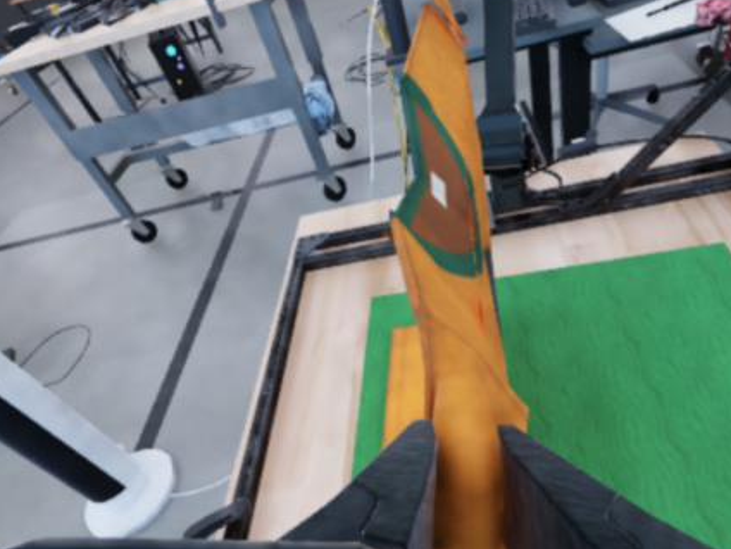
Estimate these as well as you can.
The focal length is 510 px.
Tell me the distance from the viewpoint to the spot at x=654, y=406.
It's roughly 44.4 cm from the lens.
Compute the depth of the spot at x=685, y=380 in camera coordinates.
45.3 cm, roughly.
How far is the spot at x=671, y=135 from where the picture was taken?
The spot at x=671, y=135 sits about 70.0 cm away.
